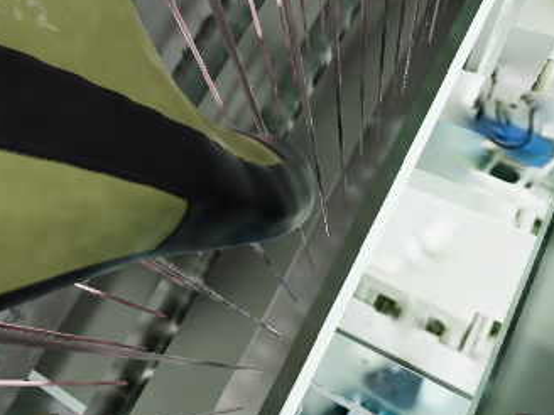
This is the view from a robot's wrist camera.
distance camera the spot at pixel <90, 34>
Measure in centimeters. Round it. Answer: 12 centimeters
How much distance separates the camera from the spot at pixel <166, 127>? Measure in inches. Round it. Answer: 5 inches
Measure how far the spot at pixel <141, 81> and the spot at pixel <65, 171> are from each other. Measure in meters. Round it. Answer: 0.04 meters
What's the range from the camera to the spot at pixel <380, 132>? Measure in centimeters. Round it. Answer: 89 centimeters
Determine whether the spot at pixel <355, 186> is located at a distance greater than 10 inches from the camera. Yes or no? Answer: yes
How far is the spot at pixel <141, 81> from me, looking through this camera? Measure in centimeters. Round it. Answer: 13 centimeters
